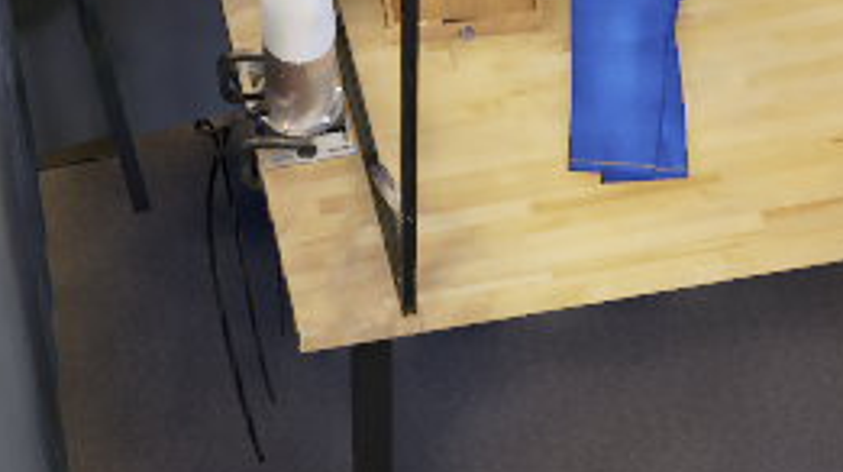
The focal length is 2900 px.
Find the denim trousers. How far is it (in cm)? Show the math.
Position in the image: (641, 75)
Edges: (571, 46), (678, 46)
Span in pixels = 678 - 571 = 107 px
True span: about 14.8 cm
Depth = focal length * true span / span in pixels = 2900 * 14.8 / 107 = 401.1 cm
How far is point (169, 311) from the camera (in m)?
4.777
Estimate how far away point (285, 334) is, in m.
4.736
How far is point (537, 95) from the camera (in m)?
4.008
